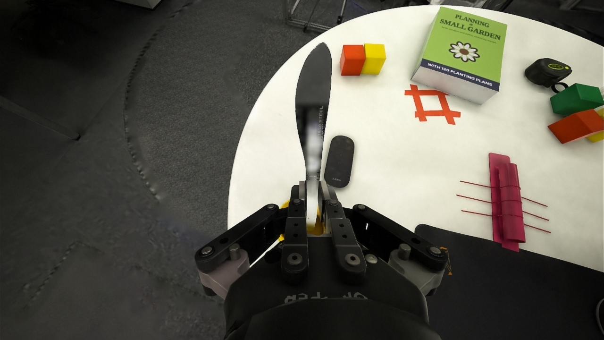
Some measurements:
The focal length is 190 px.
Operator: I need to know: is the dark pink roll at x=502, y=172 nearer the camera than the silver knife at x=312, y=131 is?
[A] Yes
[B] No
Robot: B
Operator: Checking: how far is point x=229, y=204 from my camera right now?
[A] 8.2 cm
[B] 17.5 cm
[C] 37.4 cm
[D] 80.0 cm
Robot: C
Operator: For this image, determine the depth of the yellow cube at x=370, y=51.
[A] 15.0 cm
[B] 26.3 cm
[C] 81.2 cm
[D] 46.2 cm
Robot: D
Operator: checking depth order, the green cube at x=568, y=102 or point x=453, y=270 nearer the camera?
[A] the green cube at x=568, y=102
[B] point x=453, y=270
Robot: B
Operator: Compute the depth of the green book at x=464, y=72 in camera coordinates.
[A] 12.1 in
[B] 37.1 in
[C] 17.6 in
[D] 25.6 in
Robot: C
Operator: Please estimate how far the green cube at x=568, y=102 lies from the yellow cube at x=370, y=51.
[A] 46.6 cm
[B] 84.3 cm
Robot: A
